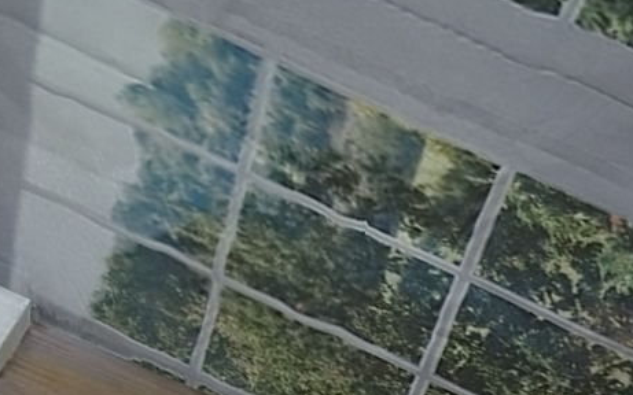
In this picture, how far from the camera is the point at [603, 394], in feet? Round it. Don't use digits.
Five feet.
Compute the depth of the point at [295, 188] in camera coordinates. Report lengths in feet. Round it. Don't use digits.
Five feet.
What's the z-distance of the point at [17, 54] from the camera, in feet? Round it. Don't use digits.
Five feet.
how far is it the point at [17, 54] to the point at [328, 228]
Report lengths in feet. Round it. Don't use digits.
One foot.
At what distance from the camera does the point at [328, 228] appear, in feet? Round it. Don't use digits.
Five feet.
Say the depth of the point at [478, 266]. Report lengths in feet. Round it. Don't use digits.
Five feet.
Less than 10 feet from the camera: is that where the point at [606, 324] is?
Yes.
